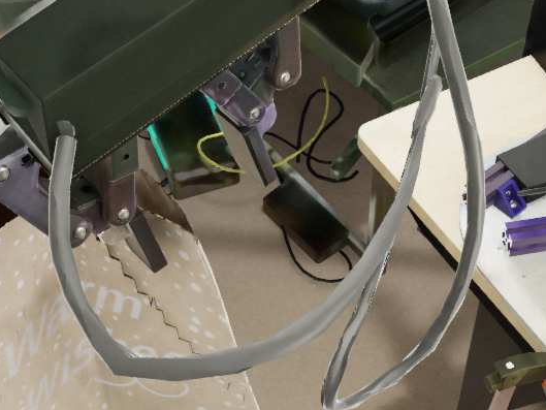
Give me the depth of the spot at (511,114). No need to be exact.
131cm.

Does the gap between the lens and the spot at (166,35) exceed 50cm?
No.

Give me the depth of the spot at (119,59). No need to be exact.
30cm.

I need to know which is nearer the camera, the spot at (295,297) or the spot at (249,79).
The spot at (249,79).

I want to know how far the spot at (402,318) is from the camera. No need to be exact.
218cm.

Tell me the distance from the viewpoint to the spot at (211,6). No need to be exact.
31cm.

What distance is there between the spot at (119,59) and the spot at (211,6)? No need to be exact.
3cm.

